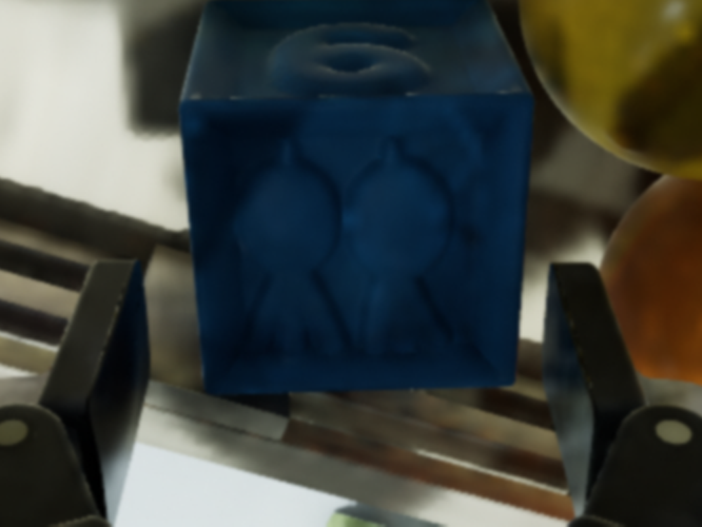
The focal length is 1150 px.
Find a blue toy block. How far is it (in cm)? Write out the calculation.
Position in the image: (330, 151)
Edge pixels: (186, 197), (528, 192)
Size in the image = √((528 − 186)² + (197 − 192)²) = 342 px
Real size ≈ 5.4 cm
Distance from the camera = focal length × real size / size in the image = 1150 × 5.4 / 342 = 18.2 cm
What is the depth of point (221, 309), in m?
0.190
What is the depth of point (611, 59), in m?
0.174
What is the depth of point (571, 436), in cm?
15.4
